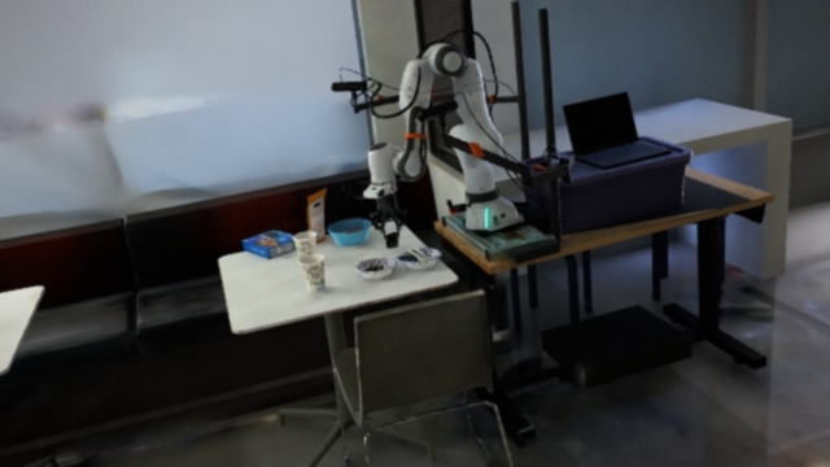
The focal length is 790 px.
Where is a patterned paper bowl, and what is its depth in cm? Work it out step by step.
Location: (366, 265)
Endpoints: (356, 271), (396, 265)
Span in pixels = sqrt((396 - 356)**2 + (271 - 265)**2) = 40 px
Real span ~ 14.1 cm
Depth = focal length * real span / span in pixels = 790 * 14.1 / 40 = 278.5 cm
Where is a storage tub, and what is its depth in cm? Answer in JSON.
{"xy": [654, 191], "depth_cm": 302.1}
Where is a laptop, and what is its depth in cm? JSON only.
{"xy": [608, 129], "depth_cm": 320.1}
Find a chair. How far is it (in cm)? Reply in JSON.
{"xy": [381, 358], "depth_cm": 240.1}
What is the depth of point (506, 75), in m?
4.131
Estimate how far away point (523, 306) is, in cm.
412.8
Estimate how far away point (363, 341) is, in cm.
234.3
